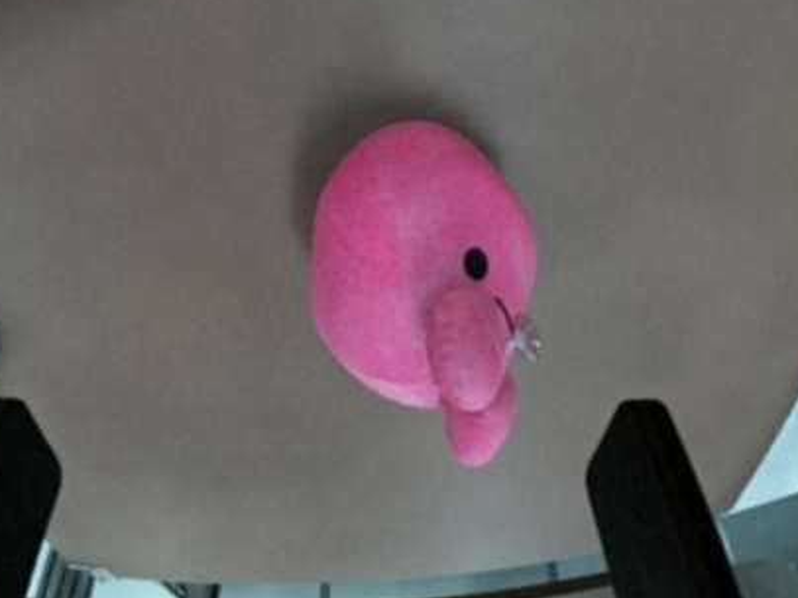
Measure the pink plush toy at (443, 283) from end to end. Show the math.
True size ≈ 16.7 cm
Opposite edges: (324, 187), (536, 359)
Apparent size = √((536 − 324)² + (359 − 187)²) = 273 px
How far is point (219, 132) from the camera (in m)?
0.404
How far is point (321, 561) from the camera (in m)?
0.835
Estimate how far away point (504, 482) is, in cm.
68.4
